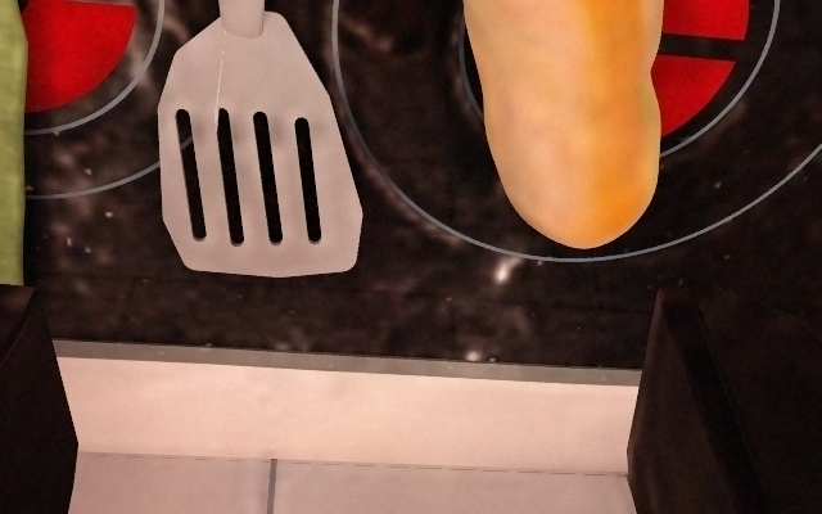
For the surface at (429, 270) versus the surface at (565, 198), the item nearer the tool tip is the surface at (565, 198).
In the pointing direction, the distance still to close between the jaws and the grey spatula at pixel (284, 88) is 9 centimetres.
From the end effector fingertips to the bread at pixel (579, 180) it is 9 centimetres.
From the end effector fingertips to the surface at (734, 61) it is 12 centimetres.
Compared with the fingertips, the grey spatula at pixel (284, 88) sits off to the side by 2 centimetres left.
